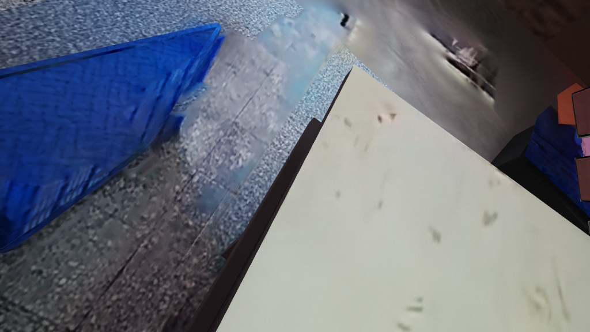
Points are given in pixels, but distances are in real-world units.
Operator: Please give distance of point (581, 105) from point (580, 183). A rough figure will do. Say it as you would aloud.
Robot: Four centimetres
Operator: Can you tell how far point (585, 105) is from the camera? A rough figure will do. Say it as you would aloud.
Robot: Seventeen centimetres
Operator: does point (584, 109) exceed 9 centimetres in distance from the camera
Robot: Yes
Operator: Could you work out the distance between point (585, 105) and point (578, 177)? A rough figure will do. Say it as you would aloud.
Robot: Four centimetres
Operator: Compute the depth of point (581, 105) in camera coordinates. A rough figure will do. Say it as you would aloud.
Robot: Seventeen centimetres
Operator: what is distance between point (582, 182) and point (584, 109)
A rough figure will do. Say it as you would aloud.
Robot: Four centimetres
